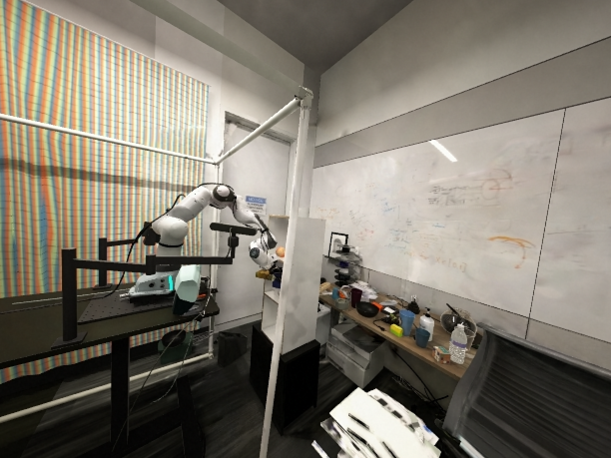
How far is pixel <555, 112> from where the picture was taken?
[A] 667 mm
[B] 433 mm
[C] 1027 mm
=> [C] 1027 mm
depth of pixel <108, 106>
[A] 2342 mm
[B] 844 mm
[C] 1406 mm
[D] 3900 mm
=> [C] 1406 mm
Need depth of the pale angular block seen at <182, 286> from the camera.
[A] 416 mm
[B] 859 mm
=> [B] 859 mm
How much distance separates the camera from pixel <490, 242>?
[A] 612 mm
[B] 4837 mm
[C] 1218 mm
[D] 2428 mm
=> [C] 1218 mm
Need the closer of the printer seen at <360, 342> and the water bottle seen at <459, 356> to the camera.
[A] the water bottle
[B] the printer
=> [A] the water bottle
